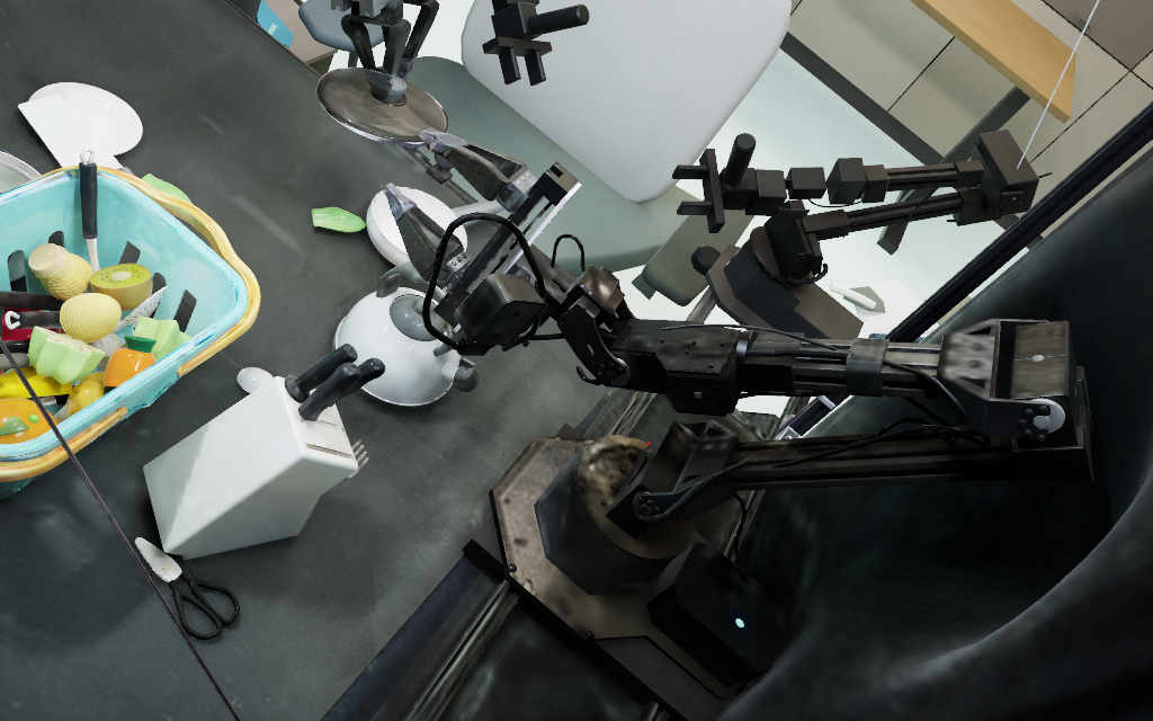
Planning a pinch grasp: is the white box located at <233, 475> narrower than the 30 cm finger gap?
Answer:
yes
